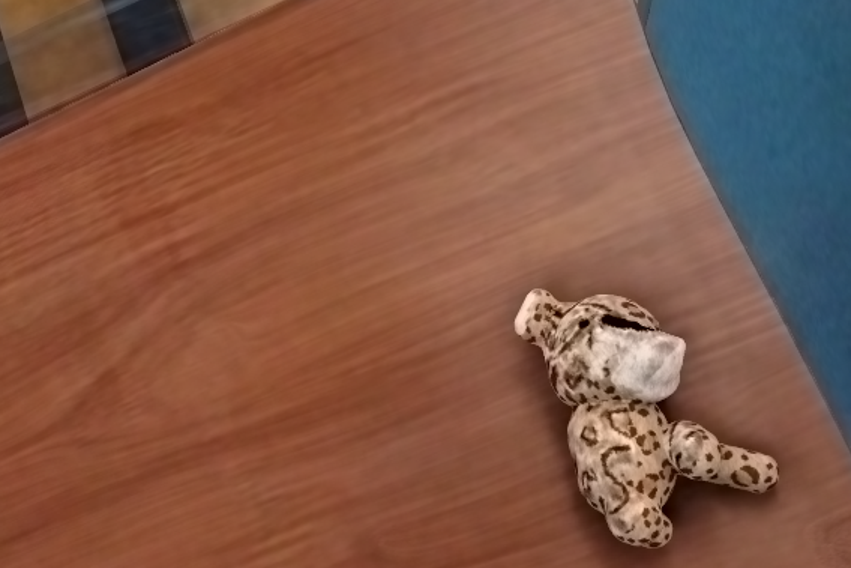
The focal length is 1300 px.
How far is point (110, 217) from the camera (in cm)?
45.4
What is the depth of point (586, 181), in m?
0.410
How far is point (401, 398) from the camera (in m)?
0.406
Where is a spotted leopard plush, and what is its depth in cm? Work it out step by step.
Location: (622, 469)
Edge pixels: (570, 451), (681, 367)
Span in the image = √((681 - 570)² + (451 - 367)²) = 139 px
True span ≈ 3.9 cm
Depth = focal length × true span / span in the image = 1300 × 3.9 / 139 = 36.5 cm
